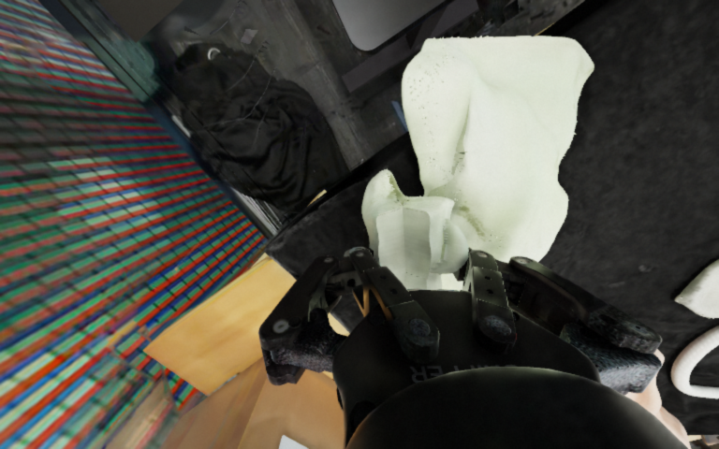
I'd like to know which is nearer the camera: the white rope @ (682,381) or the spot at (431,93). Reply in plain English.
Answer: The spot at (431,93) is nearer the lens.
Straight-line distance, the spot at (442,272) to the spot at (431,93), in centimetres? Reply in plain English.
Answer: I get 9.9 centimetres.
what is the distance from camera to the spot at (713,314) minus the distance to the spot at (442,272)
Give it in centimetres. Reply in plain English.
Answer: The spot at (713,314) is 9.4 centimetres farther back.
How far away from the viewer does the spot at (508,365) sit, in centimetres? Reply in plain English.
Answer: Around 6.6 centimetres.
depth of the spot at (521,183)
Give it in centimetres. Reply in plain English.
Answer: 14.0 centimetres, roughly.
